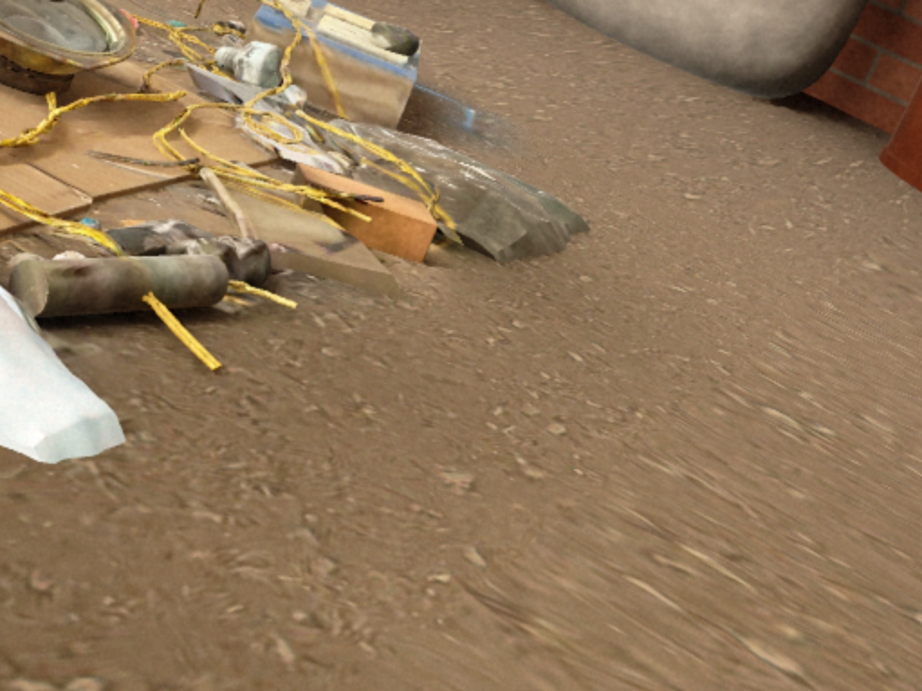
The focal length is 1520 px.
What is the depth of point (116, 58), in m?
1.026
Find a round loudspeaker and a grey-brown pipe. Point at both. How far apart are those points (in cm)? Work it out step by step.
Round loudspeaker: pixel (46, 27), depth ≈ 103.9 cm
Grey-brown pipe: pixel (186, 280), depth ≈ 79.2 cm
Gap across the image ≈ 23.4 cm
Depth gap = 103.9 − 79.2 = 24.7 cm
Distance = √(gap across the image² + depth gap²) = √(23.4² + 24.7²) = 34.0 cm
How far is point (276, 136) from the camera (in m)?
1.134
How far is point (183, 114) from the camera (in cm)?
109.7
